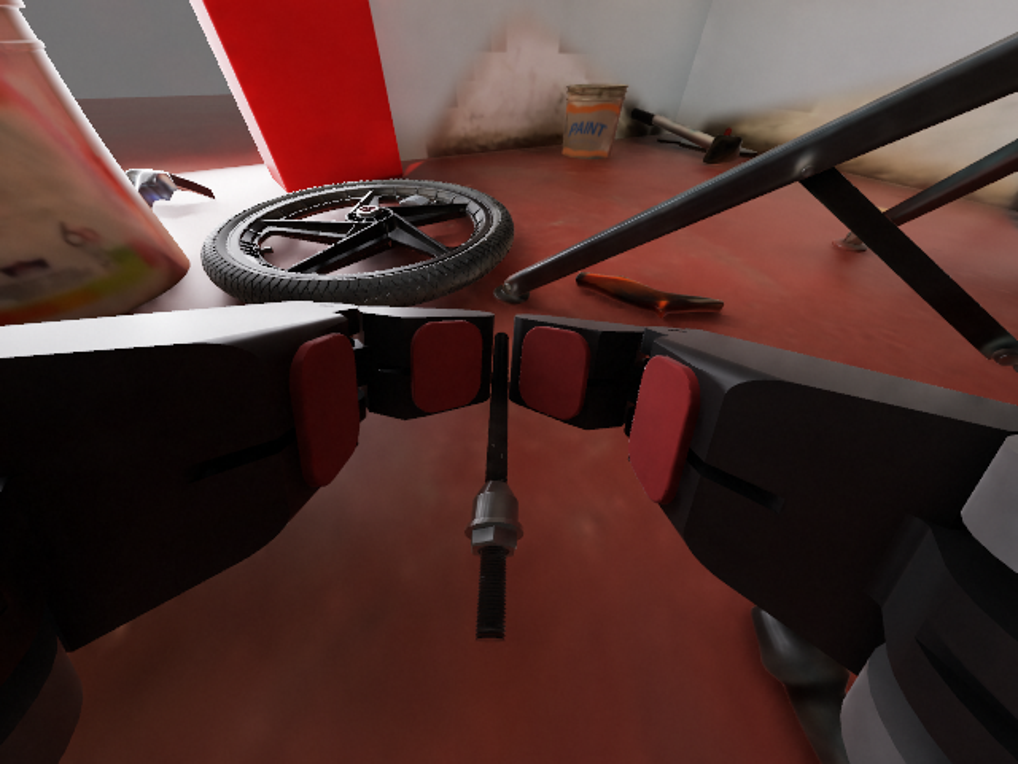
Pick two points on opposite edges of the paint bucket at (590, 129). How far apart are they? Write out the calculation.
True size: about 18.2 cm
Edges: (564, 118), (618, 122)
Size in pixels = sqrt((618 - 564)^2 + (122 - 118)^2) = 54 px
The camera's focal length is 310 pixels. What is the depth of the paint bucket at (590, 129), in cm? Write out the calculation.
Distance from the camera = focal length * true size / size in pixels = 310 * 18.2 / 54 = 104.5 cm
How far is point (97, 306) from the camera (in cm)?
39.9
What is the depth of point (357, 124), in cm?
76.8
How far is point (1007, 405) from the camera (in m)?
0.045
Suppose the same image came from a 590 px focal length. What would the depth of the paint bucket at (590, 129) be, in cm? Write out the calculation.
Distance from the camera = focal length * true size / size in pixels = 590 * 18.2 / 54 = 198.9 cm
